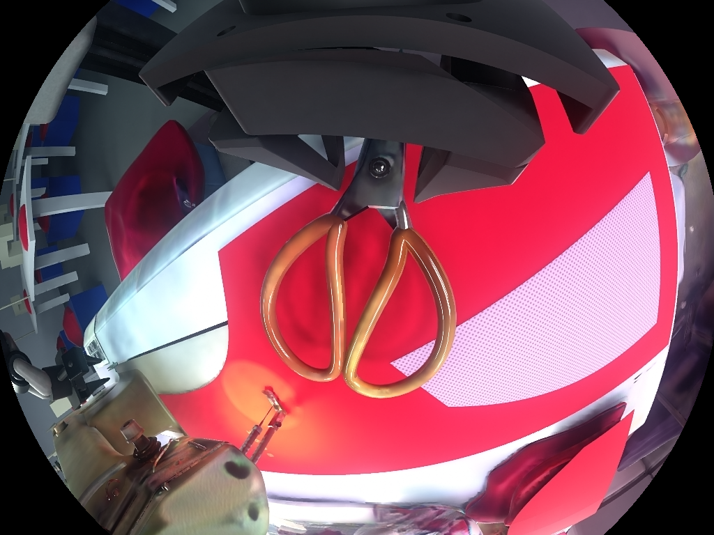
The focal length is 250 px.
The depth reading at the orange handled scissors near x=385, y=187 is 11.8 centimetres.
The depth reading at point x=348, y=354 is 14.5 centimetres.
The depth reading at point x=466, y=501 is 24.3 centimetres.
